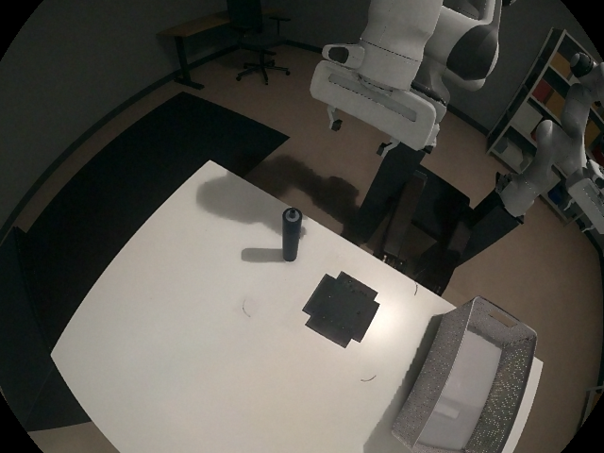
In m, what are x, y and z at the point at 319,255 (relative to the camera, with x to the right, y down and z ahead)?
(0.041, 0.068, 0.554)

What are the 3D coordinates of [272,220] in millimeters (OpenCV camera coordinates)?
(-74, -15, 590)

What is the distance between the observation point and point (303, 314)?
1.586ft

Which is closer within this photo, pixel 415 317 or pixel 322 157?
pixel 415 317

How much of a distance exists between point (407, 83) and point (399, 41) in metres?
0.061

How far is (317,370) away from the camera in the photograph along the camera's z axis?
42.6 centimetres

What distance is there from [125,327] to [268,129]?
5.921 ft

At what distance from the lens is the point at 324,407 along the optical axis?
387mm

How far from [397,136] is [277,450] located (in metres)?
0.620

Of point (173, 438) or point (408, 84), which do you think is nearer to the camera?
point (408, 84)

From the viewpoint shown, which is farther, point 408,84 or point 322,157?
point 322,157

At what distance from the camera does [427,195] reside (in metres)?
1.080

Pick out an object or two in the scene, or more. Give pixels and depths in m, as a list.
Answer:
- black cylinder [288,250]: 0.483 m
- grey container [458,347]: 0.346 m

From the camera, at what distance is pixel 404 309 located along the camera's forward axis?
50.1cm

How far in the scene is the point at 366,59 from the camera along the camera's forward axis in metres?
0.239

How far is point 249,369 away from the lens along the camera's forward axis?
417 millimetres

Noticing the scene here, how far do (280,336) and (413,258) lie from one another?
1.217m

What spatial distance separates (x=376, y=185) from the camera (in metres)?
1.067
